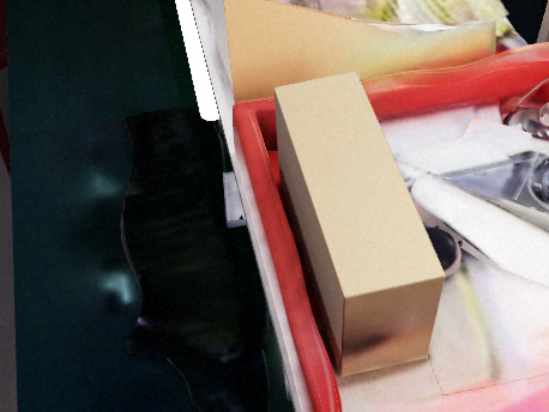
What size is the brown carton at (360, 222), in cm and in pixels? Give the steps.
True size ≈ 22.2 cm
Edge pixels: (316, 79), (404, 362)
Apparent size = √((404 − 316)² + (362 − 79)²) = 296 px
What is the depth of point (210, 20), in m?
0.875
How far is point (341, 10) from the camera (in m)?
0.837
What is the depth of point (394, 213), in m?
0.533
